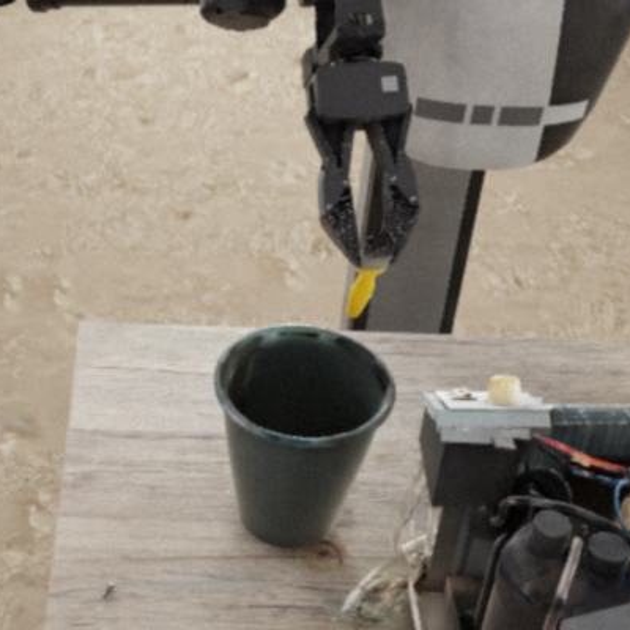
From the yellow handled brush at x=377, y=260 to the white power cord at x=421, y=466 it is 0.7 ft.
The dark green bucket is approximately 0.5 ft in width.
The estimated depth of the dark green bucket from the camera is 4.0 ft.
